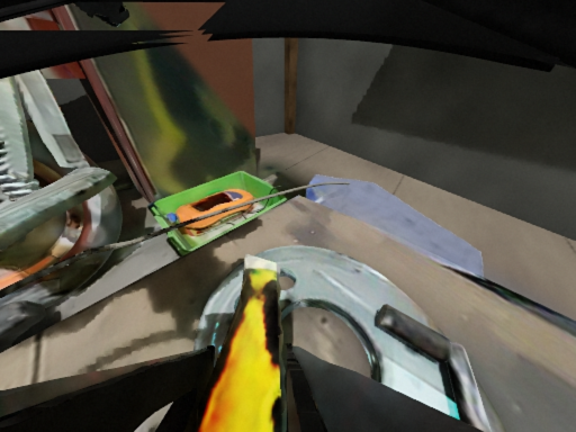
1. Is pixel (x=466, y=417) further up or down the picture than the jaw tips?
Down.
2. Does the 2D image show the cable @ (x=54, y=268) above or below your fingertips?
Above.
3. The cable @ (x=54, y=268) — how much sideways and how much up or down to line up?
9.0 inches left, 0.8 inches up.
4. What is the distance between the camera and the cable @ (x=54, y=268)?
7.3 inches.
